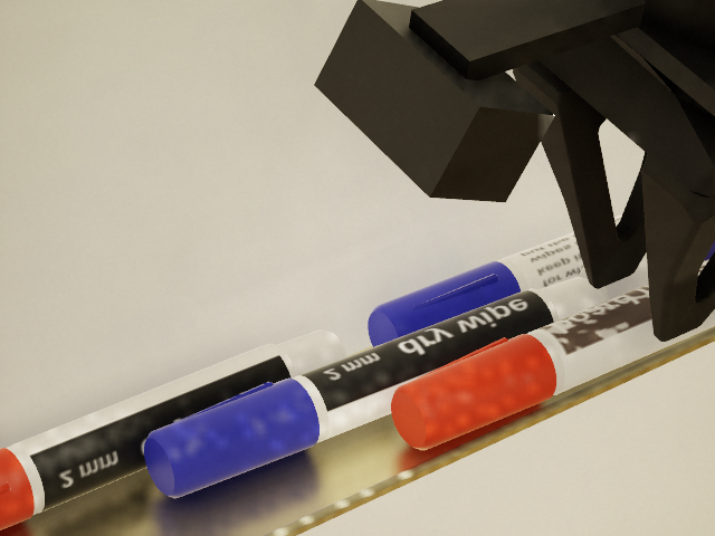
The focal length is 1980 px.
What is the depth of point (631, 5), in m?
0.423
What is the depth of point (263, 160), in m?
0.502
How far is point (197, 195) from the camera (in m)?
0.493
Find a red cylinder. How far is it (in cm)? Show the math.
Location: (479, 377)
Edge pixels: (394, 424), (550, 357)
Size in pixels = √((550 - 394)² + (424 - 357)²) = 170 px
Real size ≈ 4.4 cm
Distance = focal length × real size / size in pixels = 1980 × 4.4 / 170 = 51.2 cm
